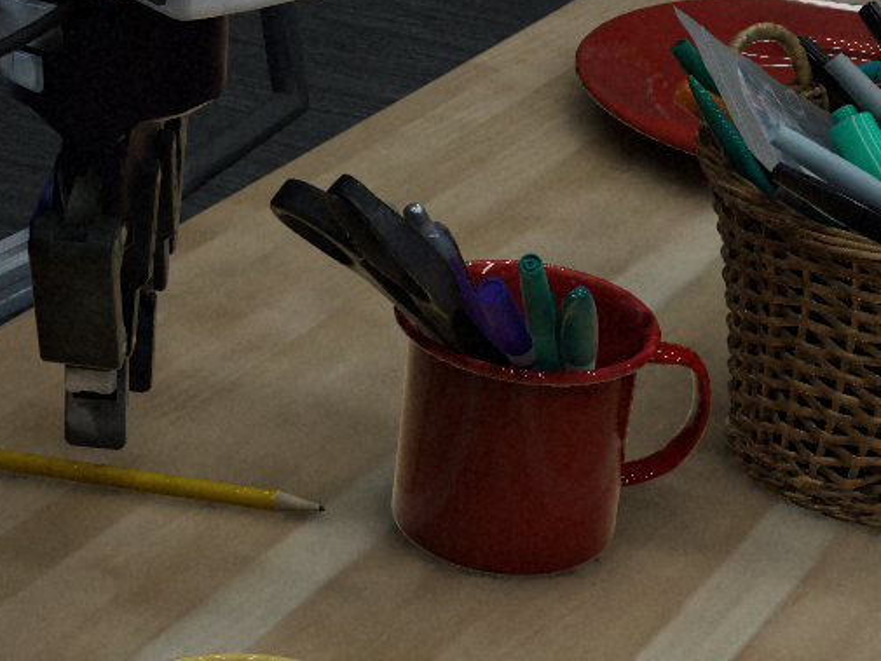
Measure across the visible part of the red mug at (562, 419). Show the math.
Actual size ≈ 11.1 cm
Edge pixels: (401, 418), (708, 421)
Apparent size = √((708 − 401)² + (421 − 418)²) = 307 px
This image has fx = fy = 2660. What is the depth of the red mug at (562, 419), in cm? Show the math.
Distance = focal length × actual size / apparent size = 2660 × 11.1 / 307 = 96.2 cm
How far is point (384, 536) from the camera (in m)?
0.931
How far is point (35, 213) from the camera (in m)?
1.302
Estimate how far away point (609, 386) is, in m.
0.888
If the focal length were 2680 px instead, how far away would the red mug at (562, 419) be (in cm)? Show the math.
Distance = focal length × actual size / apparent size = 2680 × 11.1 / 307 = 96.9 cm
